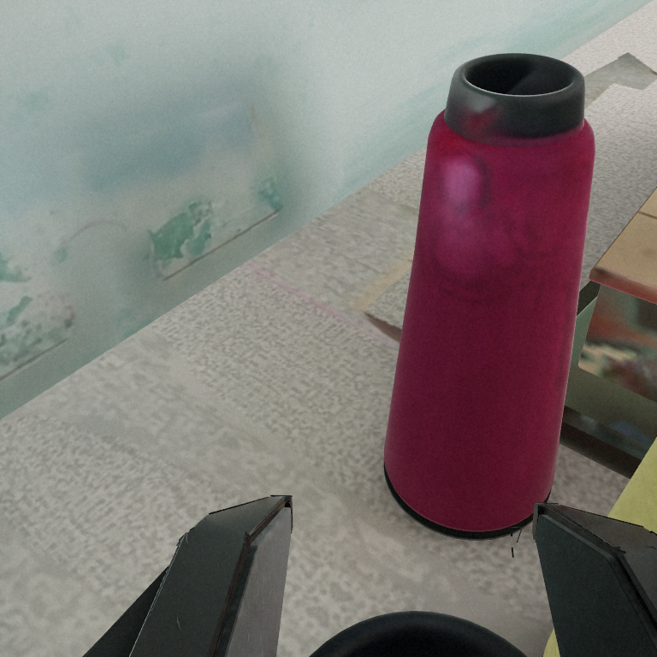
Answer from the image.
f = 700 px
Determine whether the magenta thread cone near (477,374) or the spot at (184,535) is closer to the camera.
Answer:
the spot at (184,535)
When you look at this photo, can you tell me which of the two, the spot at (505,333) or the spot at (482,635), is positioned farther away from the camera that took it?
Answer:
the spot at (505,333)
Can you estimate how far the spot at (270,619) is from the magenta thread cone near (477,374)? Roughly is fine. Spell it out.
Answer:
fifteen centimetres
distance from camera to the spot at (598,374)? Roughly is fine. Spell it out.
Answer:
twenty-seven centimetres
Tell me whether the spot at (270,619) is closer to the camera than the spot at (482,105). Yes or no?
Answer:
yes
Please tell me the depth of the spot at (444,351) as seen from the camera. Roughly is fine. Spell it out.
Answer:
twenty-two centimetres
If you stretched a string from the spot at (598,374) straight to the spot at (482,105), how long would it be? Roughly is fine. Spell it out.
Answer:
fourteen centimetres
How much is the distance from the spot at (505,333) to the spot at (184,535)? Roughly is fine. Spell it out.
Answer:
sixteen centimetres
